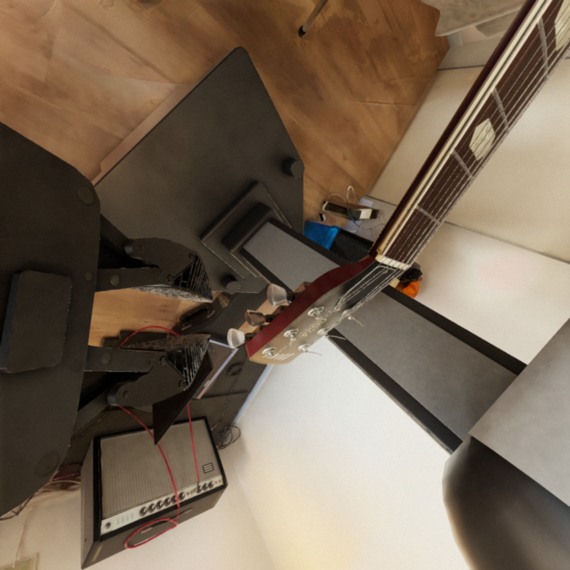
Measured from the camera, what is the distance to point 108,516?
3.361 feet

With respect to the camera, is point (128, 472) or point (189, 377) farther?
point (128, 472)

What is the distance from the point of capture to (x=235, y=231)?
2.442 ft

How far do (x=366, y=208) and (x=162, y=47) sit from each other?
0.973 metres

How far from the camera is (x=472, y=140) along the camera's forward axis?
143 millimetres

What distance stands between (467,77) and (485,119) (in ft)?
5.179

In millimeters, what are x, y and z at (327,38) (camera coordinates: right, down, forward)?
(160, -926, 935)

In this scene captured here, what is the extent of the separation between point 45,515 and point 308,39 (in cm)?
234.6

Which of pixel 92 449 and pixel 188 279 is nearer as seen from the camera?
pixel 188 279

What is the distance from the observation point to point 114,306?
99.8 cm

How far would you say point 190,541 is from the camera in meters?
1.347

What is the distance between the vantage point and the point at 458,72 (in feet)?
4.001

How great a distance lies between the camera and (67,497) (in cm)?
126.8

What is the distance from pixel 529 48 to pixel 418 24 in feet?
4.991

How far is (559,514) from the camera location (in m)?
0.107

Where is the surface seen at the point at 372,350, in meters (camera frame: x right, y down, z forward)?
(0.140, 0.105, 0.397)

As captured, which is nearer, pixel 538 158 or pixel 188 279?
pixel 188 279
